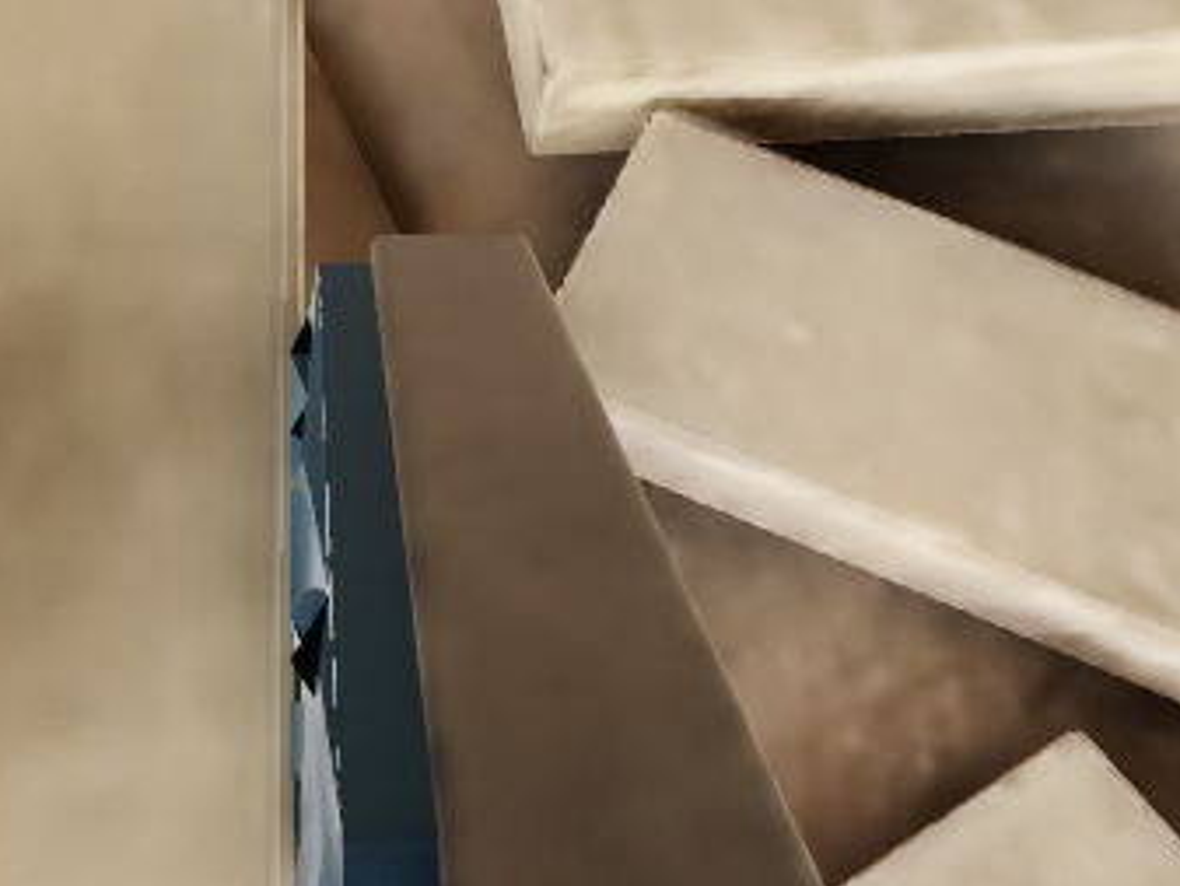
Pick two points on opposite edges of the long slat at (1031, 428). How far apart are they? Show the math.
Real size ≈ 2.4 cm
Edges: (956, 608), (1096, 276)
Size in pixels = sqrt((1096 - 956)^2 + (608 - 276)^2) = 360 px
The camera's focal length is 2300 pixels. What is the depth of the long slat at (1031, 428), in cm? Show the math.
Depth = focal length * real size / size in pixels = 2300 * 2.4 / 360 = 15.3 cm
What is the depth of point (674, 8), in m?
0.156
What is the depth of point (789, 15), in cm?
15.6
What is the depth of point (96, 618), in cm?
8.4
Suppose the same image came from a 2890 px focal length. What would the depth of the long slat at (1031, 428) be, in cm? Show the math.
Depth = focal length * real size / size in pixels = 2890 * 2.4 / 360 = 19.3 cm
